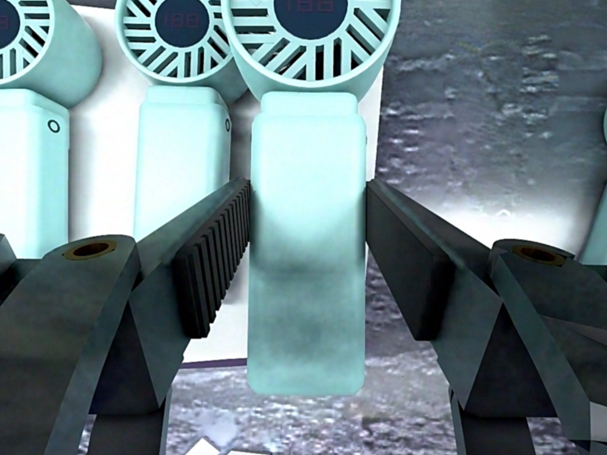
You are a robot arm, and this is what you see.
(1) Is the mint green handheld fan at pixel (309, 246) at less than 6.7 cm from the camera?
Solution: no
(2) Distance of pixel (32, 246) from the lens?
Solution: 13.2 cm
(3) does pixel (364, 333) sit further than 4.9 cm away from the lens
Solution: yes
(4) Order pixel (33, 168) and pixel (300, 383) by distance to the camera: which is closest?
Solution: pixel (300, 383)
(5) Which object has the greater depth, pixel (478, 401) or pixel (238, 383)?
Solution: pixel (238, 383)
(6) If I'm looking through this camera, how far away is pixel (274, 286)?
Solution: 9.4 cm
(7) For the log: distance between the mint green handheld fan at pixel (309, 246) and pixel (478, 401)?
Solution: 6.2 cm
